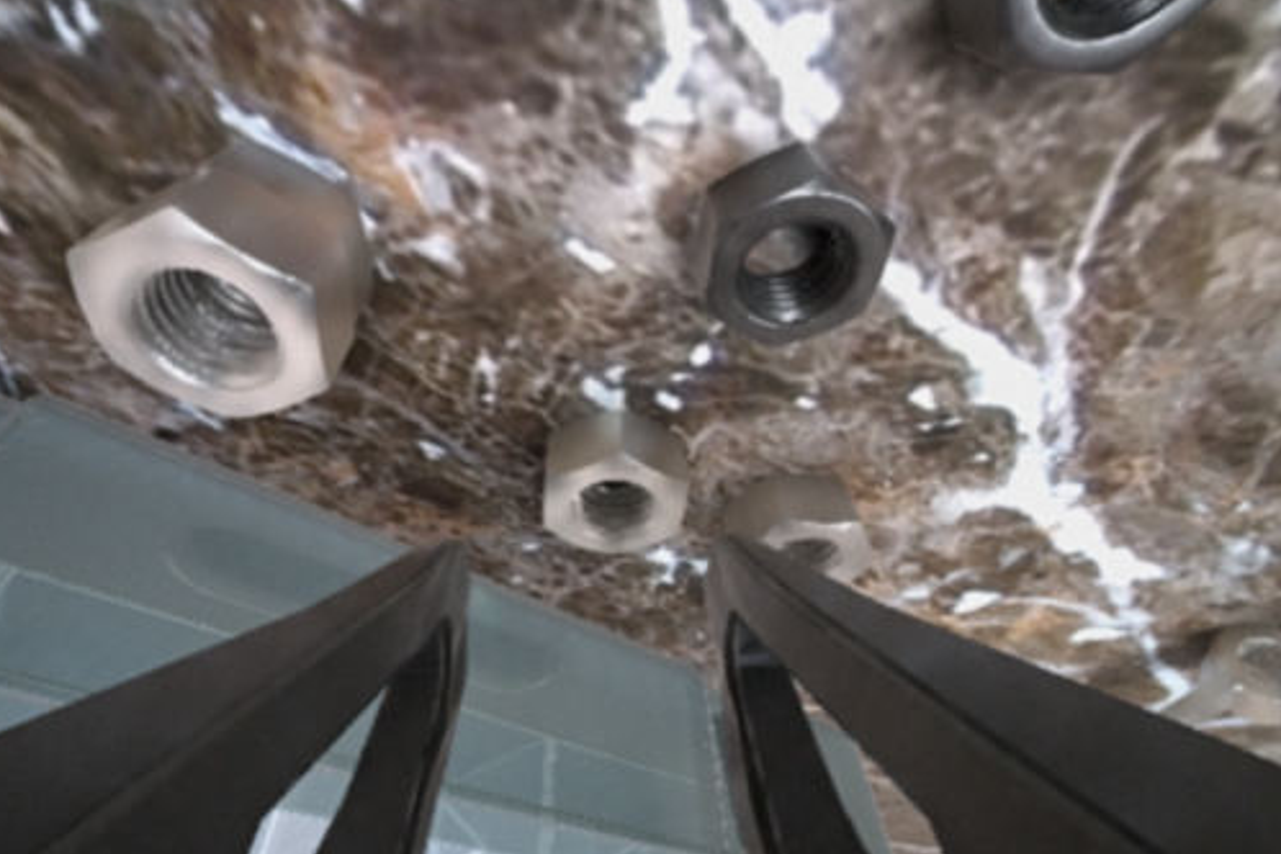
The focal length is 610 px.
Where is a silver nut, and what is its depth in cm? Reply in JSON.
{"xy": [646, 441], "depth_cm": 10.0}
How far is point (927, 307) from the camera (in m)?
0.089
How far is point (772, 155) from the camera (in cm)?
7.3
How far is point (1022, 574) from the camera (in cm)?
13.5
